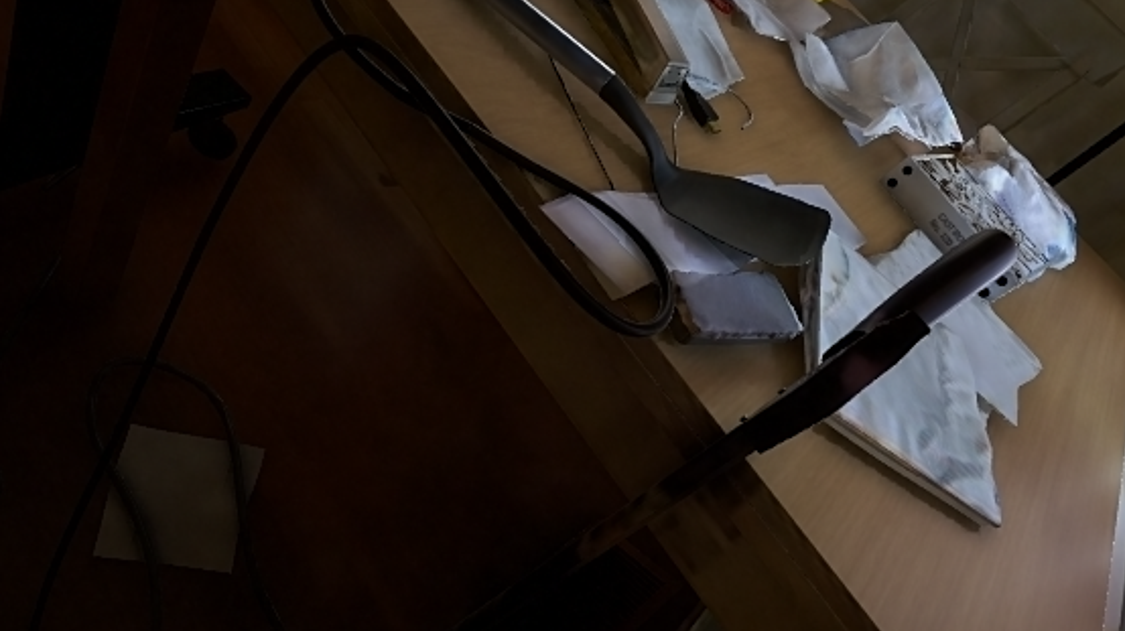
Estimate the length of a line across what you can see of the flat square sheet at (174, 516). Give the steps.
True span ≈ 15.9 cm
Opposite edges: (168, 563), (186, 434)
Span in pixels = sqrt((186 - 168)^2 + (563 - 434)^2) = 130 px
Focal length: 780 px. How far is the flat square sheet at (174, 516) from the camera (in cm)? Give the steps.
Depth = focal length * true span / span in pixels = 780 * 15.9 / 130 = 95.4 cm
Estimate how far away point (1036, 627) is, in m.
0.473
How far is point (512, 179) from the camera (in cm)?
47.9
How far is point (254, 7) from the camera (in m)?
1.607
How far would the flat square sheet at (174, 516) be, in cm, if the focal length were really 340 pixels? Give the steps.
Depth = focal length * true span / span in pixels = 340 * 15.9 / 130 = 41.6 cm
